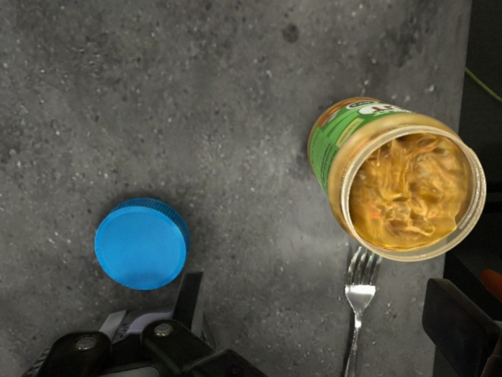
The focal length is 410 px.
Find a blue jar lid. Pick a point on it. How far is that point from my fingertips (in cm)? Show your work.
Where the fingertips would meet: at (309, 282), depth ~ 16.9 cm
Blue jar lid: at (146, 252), depth ~ 31.9 cm
Ahead = object depth - fingertip depth = 31.9 - 16.9 = 15.0 cm
Right of the fingertips ~ -10.7 cm
Down from the fingertips ~ 1.1 cm
Total distance = sqrt(ahead**2 + right**2 + down**2) = sqrt(15.0**2 + (-10.7)**2 + 1.1**2) = 18.5 cm
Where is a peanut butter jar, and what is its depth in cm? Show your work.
Location: (369, 188)
Edges: (371, 250), (415, 113)
Span in pixels = sqrt((415 - 371)**2 + (250 - 113)**2) = 144 px
Physical span ~ 7.2 cm
Depth = focal length * physical span / span in pixels = 410 * 7.2 / 144 = 20.5 cm
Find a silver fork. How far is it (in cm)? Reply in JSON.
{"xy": [362, 298], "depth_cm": 34.3}
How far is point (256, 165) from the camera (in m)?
0.314
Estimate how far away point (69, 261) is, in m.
0.341
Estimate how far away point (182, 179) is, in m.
0.318
